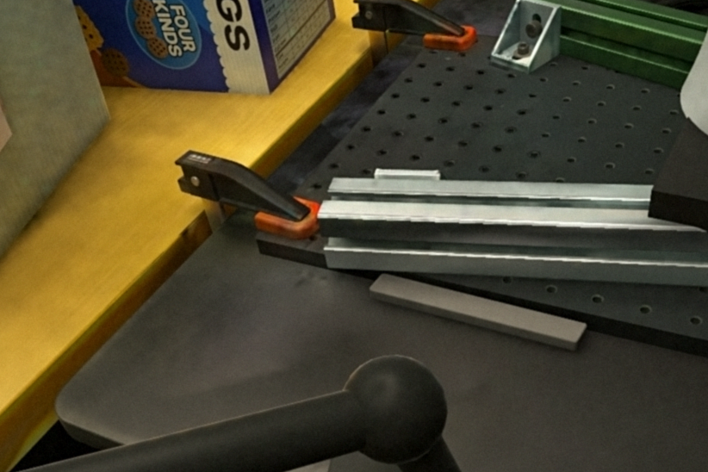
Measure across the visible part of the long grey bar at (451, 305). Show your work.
True span: about 12.5 cm
Edge pixels: (372, 285), (583, 338)
Apparent span = sqrt((583 - 372)^2 + (338 - 285)^2) = 218 px
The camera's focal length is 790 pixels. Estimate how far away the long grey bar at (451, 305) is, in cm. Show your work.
Depth = focal length * true span / apparent span = 790 * 12.5 / 218 = 45.3 cm
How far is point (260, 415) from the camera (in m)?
0.24
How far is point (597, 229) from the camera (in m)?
0.41
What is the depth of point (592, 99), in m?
0.58
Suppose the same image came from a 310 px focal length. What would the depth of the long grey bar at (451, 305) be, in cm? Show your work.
Depth = focal length * true span / apparent span = 310 * 12.5 / 218 = 17.8 cm
